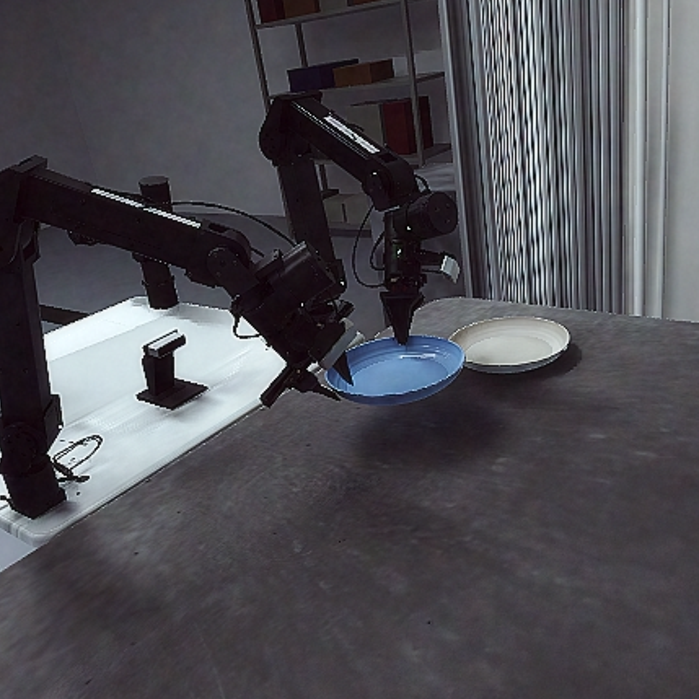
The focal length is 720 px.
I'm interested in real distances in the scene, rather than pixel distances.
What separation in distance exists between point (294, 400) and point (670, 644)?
0.682m

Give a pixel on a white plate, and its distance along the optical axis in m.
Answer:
(514, 356), 1.179 m

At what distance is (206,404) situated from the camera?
3.895ft

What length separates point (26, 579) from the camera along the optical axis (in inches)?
33.21

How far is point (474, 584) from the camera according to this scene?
0.721 m

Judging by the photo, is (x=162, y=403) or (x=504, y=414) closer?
(x=504, y=414)

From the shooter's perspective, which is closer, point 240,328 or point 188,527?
point 188,527

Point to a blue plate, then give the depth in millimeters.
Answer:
(444, 360), 1048 millimeters

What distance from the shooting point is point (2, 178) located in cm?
76.5

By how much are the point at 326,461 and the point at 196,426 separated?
0.256m

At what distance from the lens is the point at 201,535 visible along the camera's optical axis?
2.850 feet

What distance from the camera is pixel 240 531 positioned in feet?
2.830

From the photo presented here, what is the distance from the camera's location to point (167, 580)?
80.1 centimetres

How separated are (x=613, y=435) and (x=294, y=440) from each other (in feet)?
1.434

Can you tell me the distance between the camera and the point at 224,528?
874 mm

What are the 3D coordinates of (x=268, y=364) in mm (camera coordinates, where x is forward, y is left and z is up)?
(1305, 147, -27)

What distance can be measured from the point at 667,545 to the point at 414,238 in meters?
0.554

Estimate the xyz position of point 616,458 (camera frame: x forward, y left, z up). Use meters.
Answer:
(0.879, -0.327, -0.134)

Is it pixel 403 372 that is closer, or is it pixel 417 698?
pixel 417 698
